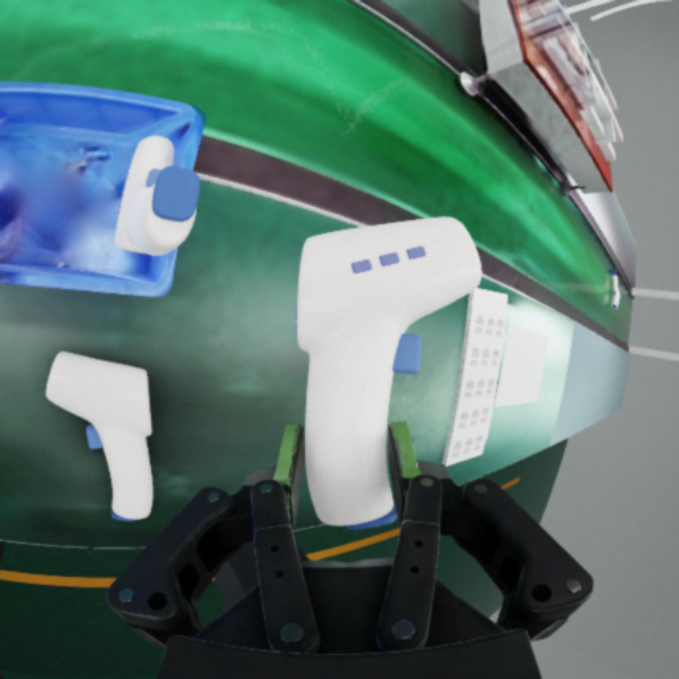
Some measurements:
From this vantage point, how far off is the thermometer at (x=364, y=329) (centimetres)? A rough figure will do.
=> 14
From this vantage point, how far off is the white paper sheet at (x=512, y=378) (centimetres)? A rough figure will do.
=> 59
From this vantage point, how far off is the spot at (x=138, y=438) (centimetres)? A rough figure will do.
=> 23
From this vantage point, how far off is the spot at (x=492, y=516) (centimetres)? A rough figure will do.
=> 9
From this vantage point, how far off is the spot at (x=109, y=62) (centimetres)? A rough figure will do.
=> 20
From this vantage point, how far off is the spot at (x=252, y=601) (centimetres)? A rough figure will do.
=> 7
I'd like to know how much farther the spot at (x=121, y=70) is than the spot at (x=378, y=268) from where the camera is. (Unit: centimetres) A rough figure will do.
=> 7
